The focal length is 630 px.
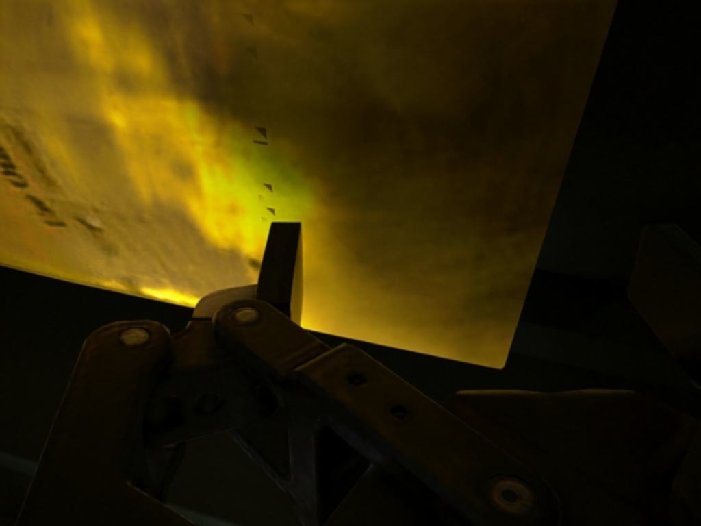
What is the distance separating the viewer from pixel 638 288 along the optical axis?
0.519 ft

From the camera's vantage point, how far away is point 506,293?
0.680ft

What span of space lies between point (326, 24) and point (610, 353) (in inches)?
8.52

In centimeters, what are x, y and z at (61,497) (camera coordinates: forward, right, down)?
(7.8, -3.5, 2.9)

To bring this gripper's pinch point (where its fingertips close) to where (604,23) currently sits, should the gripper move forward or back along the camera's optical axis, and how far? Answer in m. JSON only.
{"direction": "back", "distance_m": 0.031}

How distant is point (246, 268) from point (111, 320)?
118 millimetres

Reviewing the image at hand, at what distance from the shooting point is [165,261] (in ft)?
0.803

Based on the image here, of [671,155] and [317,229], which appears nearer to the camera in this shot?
[317,229]

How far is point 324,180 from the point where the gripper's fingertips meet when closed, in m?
0.047

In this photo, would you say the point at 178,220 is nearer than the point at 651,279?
No

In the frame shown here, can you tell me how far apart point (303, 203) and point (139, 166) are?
57 mm

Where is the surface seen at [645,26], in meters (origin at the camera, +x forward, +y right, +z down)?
(0.231, 0.108, -0.086)

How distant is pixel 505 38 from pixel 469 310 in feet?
0.323

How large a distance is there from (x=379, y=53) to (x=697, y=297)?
0.301 ft

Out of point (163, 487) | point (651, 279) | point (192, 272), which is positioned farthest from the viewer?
point (192, 272)

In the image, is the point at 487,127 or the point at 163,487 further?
the point at 487,127

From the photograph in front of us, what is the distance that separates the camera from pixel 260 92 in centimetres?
17.6

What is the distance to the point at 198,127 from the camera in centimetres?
19.1

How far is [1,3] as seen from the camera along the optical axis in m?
0.179

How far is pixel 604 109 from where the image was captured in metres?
0.258

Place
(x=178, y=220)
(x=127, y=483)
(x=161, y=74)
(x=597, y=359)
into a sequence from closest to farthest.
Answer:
(x=127, y=483), (x=161, y=74), (x=178, y=220), (x=597, y=359)

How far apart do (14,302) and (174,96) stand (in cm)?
19.8

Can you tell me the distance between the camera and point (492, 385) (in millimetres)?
290

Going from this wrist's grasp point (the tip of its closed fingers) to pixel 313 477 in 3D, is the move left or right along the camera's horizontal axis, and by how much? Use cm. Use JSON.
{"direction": "left", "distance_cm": 3.5}

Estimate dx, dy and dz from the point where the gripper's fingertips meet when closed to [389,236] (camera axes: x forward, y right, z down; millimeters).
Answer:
(30, -17, -1)

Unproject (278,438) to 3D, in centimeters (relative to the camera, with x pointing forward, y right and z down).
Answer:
(11.7, -1.3, 3.2)

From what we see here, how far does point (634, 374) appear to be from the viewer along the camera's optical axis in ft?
0.961
